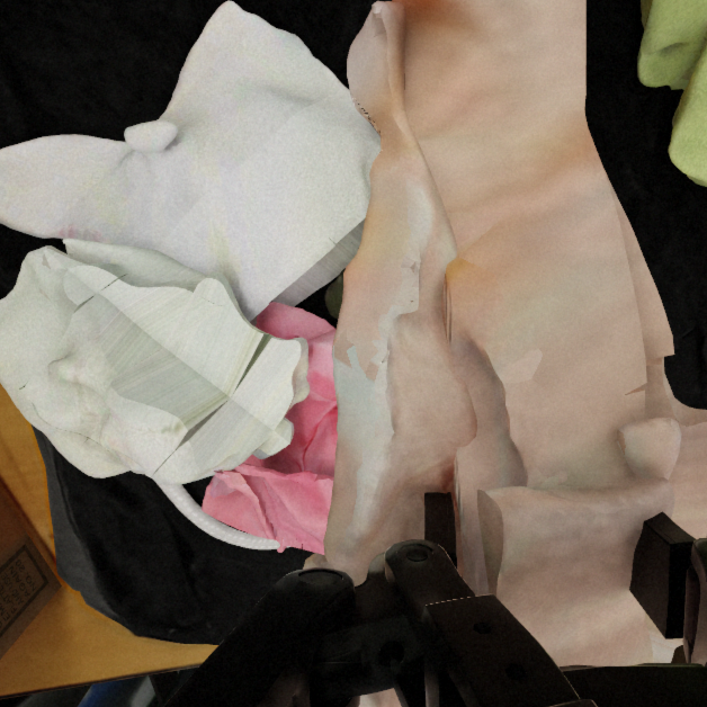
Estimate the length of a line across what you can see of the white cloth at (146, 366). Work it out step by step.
Actual span ≈ 12.4 cm
Edges: (133, 472), (161, 252)
Apparent span = √((161 − 133)² + (472 − 252)²) = 222 px
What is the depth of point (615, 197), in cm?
16.6
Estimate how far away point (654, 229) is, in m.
0.400
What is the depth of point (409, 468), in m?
0.153
